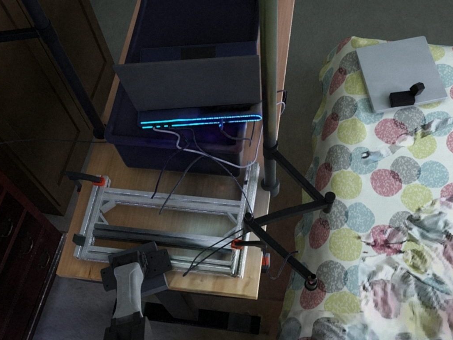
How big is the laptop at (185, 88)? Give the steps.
Physical size ≈ 35.5 cm
Edge pixels: (126, 93), (260, 83)
Size in the image = sqrt((260 - 126)^2 + (93 - 83)^2) = 134 px
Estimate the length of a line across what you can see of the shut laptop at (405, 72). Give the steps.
Physical size ≈ 31.0 cm
Edge pixels: (363, 81), (436, 67)
Size in the image = sqrt((436 - 363)^2 + (81 - 67)^2) = 74 px
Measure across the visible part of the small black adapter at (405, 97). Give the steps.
Physical size ≈ 13.0 cm
Edge pixels: (390, 103), (422, 91)
Size in the image = sqrt((422 - 390)^2 + (103 - 91)^2) = 34 px
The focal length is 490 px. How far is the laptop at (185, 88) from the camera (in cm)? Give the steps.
Distance = focal length * physical size / size in the image = 490 * 35.5 / 134 = 129.8 cm
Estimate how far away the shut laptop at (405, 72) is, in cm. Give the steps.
Distance = focal length * physical size / size in the image = 490 * 31.0 / 74 = 205.3 cm
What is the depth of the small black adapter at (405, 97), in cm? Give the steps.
Distance = focal length * physical size / size in the image = 490 * 13.0 / 34 = 187.4 cm
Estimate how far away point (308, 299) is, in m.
1.759
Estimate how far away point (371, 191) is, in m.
1.841
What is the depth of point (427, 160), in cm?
189.1
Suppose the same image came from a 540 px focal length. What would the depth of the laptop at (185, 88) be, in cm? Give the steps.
Distance = focal length * physical size / size in the image = 540 * 35.5 / 134 = 143.1 cm
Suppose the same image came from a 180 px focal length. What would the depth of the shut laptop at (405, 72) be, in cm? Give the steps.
Distance = focal length * physical size / size in the image = 180 * 31.0 / 74 = 75.4 cm
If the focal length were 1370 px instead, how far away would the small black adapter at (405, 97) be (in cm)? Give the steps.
Distance = focal length * physical size / size in the image = 1370 * 13.0 / 34 = 523.8 cm
